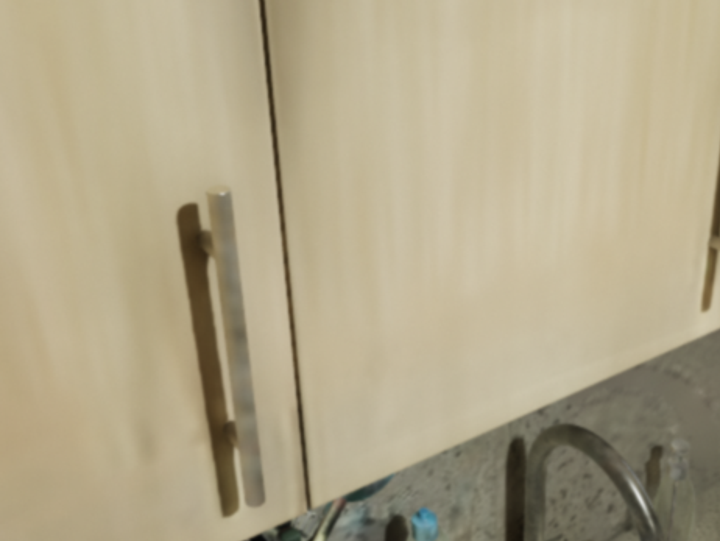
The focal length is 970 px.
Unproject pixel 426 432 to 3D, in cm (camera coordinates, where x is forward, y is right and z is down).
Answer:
(66.0, 4.5, 11.0)

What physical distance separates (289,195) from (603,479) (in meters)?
0.930

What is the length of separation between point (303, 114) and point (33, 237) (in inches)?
5.86

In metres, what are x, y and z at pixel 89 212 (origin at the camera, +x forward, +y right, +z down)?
(0.473, -0.130, -0.028)

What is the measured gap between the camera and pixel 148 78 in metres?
0.461

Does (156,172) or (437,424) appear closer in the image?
(156,172)

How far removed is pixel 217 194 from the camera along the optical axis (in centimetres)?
46.6

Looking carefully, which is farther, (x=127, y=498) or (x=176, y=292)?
(x=127, y=498)

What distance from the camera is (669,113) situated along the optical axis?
65.8 centimetres

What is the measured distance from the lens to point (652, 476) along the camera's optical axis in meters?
1.377

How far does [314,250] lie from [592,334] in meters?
0.260

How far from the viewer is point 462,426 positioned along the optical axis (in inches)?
26.61

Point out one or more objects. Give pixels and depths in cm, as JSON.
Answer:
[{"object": "faucet", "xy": [638, 502], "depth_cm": 98.4}]

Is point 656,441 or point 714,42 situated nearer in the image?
point 714,42

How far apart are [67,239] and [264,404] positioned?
0.535ft

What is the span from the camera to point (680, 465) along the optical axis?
1293 millimetres

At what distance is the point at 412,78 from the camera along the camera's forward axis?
0.539 meters

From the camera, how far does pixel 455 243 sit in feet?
1.985
